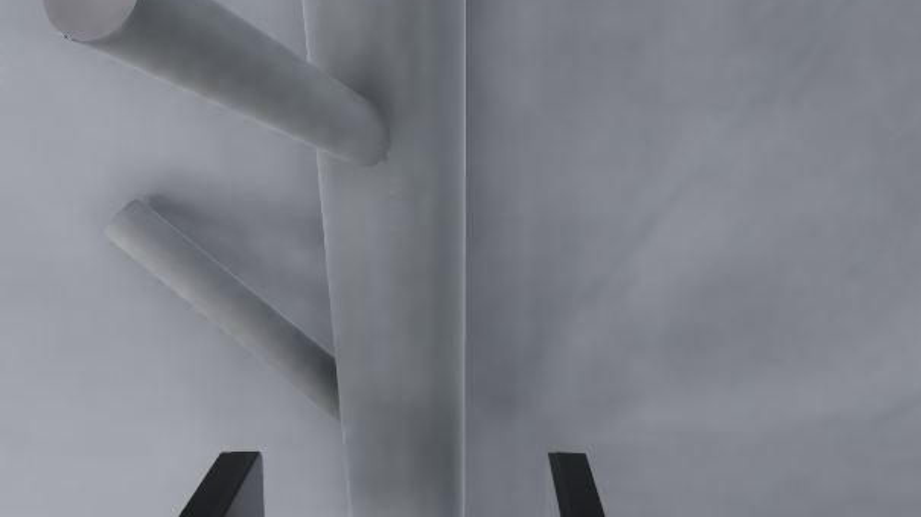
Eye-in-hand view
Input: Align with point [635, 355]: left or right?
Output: right
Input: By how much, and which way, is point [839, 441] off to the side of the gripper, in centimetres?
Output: 9.0 to the right
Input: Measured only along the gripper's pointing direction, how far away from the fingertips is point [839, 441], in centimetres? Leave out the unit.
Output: 3.0
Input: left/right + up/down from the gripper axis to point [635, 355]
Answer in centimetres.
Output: 4.3 to the right; 2.0 up
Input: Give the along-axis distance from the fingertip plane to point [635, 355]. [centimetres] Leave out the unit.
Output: 1.8
